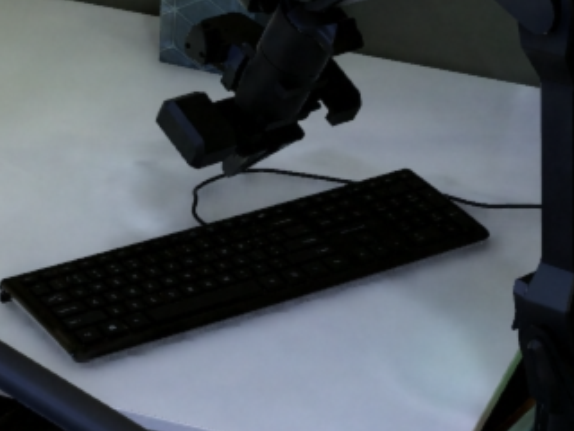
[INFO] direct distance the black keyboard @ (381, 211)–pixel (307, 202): 0.07 m
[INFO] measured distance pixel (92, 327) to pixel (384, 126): 0.54 m
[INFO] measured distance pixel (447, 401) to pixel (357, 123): 0.55 m
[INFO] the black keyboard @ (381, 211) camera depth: 2.25 m
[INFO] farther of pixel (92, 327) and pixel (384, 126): Pixel (384, 126)
